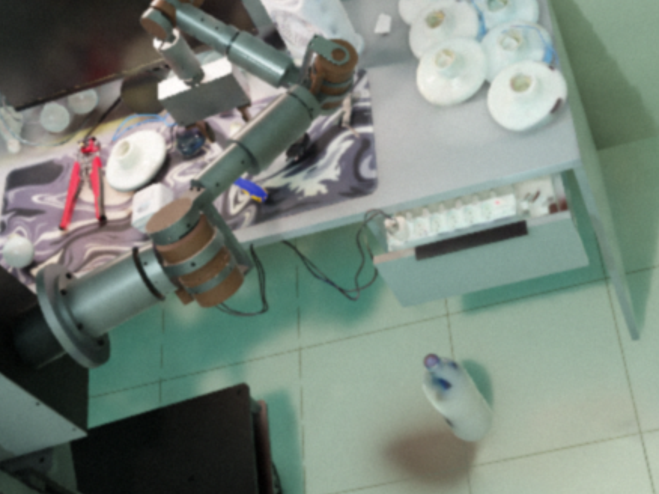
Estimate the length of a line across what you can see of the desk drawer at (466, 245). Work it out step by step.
Actual size ≈ 35.8 cm
Edge pixels: (376, 268), (574, 218)
Apparent size = √((574 − 376)² + (268 − 218)²) = 204 px
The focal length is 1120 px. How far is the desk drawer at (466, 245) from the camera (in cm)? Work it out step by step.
Distance from the camera = focal length × actual size / apparent size = 1120 × 35.8 / 204 = 196.5 cm
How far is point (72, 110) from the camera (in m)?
2.390
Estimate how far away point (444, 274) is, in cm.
202.8
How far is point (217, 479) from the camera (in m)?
2.217
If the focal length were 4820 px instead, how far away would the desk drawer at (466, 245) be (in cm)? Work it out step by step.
Distance from the camera = focal length × actual size / apparent size = 4820 × 35.8 / 204 = 845.9 cm
